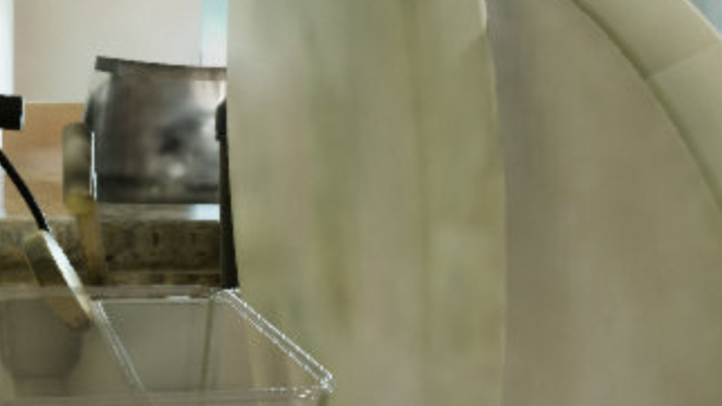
1. Let me know the depth of the spot at pixel (187, 178). A rough figure will do. Don't use digits.
Eighty-one centimetres.
2. How far away from the viewer does the spot at pixel (348, 115) sit? A rough figure will do. Don't use digits.
Twenty-five centimetres.
3. I'm wondering how far the spot at pixel (39, 128) is from the spot at pixel (662, 113). A rough figure will do. Don't use digits.
One hundred fourteen centimetres.
4. Need the closer of the spot at pixel (315, 223) and the spot at pixel (236, 167) to the camera.
The spot at pixel (315, 223).
5. The spot at pixel (662, 113) — depth? A rough figure will do. Don't use digits.
Seventeen centimetres.
6. Work out how far the spot at pixel (528, 59) is from the camera's viewpoint. A rough figure will do. Don't use digits.
Twenty centimetres.
7. Kindly provide the distance between the spot at pixel (187, 178) and the spot at pixel (236, 167). A rough figure will do. Don't use digits.
Forty centimetres.
8. At what distance from the camera does the spot at pixel (39, 128) appear? A rough figure will do. Don't use digits.
One hundred twenty-two centimetres.
